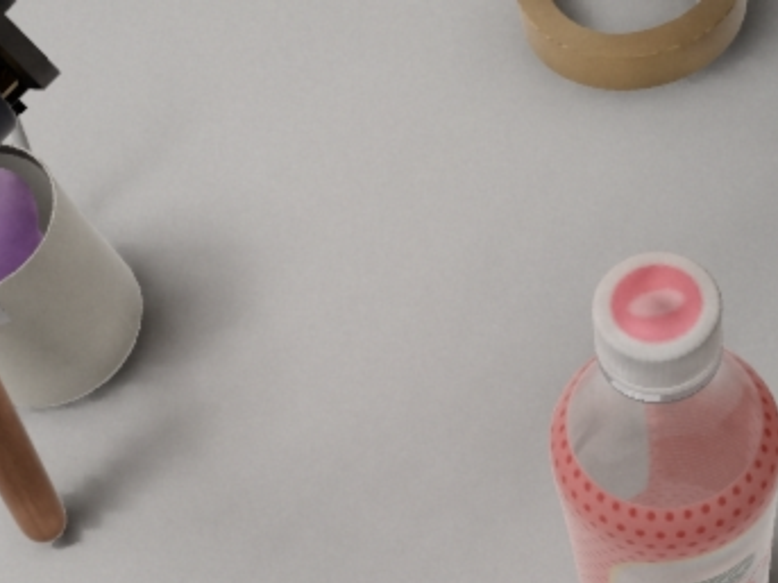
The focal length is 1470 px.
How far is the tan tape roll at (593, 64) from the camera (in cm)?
63.8
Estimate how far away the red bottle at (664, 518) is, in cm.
41.0
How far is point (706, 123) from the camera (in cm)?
62.3
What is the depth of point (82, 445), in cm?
60.8
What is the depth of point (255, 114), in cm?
67.0
